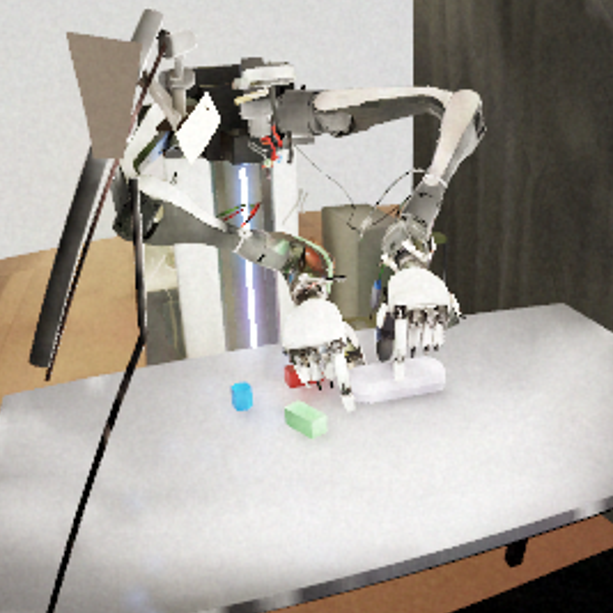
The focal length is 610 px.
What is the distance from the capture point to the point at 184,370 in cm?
107.1

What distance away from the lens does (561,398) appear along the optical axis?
3.076ft

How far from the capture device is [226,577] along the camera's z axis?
1.988ft

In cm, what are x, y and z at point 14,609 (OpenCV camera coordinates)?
(-32.4, 31.5, 55.6)

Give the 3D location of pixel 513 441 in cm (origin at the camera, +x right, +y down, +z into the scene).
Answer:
(29.6, 18.6, 82.7)

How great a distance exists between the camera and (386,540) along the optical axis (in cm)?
65.2

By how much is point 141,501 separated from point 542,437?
0.571 m

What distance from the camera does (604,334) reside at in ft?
3.866

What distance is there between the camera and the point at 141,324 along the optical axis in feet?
1.154

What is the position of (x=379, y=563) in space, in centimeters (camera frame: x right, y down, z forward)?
(8.0, 27.6, 61.8)

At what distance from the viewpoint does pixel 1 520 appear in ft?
2.294

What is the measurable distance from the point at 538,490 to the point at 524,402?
0.226 metres

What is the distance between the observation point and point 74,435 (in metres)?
0.887

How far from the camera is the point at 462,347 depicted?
1.120 metres
